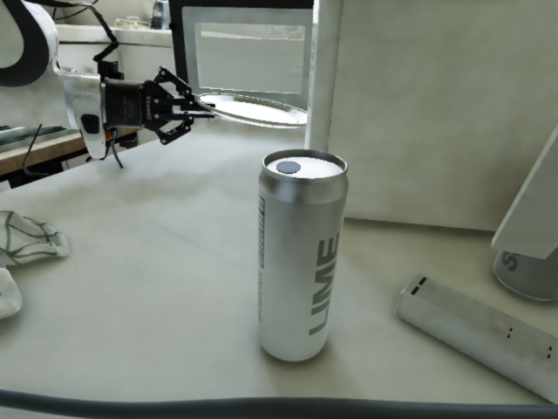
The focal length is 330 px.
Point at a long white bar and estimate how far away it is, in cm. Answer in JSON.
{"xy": [489, 331], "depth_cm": 26.0}
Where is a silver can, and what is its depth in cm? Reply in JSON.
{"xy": [306, 227], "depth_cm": 19.7}
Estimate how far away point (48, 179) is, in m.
0.551
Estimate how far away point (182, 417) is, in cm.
15.8
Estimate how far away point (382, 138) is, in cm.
39.0
